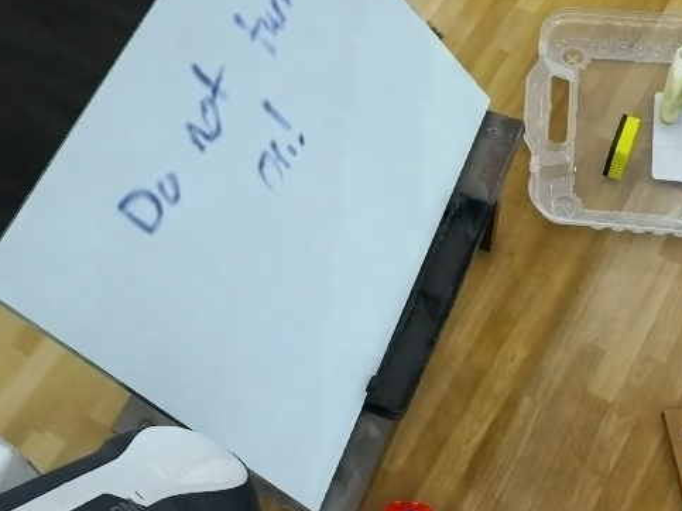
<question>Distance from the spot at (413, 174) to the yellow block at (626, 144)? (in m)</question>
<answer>Approximately 0.324m.</answer>
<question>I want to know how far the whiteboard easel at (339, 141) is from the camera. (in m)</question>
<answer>That's 0.765m.</answer>
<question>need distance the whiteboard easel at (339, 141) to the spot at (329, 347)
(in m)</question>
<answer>It's about 0.158m.</answer>
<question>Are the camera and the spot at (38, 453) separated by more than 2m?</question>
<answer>no</answer>
